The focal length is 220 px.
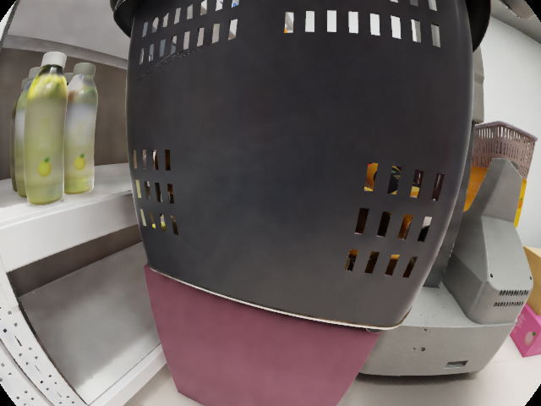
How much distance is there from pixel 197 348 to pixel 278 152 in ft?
1.05

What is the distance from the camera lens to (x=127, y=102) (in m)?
0.20

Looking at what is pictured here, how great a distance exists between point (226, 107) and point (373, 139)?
0.371 ft

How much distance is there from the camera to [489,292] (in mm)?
311

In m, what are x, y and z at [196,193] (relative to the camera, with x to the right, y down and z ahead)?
(-0.067, -0.009, 0.197)

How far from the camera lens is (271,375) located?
0.26 m

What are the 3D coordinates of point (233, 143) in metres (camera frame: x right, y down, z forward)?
(-0.029, -0.047, 0.172)

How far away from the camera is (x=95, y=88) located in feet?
0.77

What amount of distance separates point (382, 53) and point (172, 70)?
0.590 feet

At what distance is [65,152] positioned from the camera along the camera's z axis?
0.22 meters

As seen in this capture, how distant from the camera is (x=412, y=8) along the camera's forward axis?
3.87 inches

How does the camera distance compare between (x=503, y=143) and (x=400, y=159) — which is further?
(x=503, y=143)

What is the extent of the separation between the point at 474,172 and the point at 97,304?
5.400ft

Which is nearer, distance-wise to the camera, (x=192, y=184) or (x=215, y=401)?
(x=192, y=184)

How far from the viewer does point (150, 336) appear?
1.362 ft

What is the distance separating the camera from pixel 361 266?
0.545 feet

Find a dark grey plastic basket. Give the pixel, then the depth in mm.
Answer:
(262, 130), 162 mm
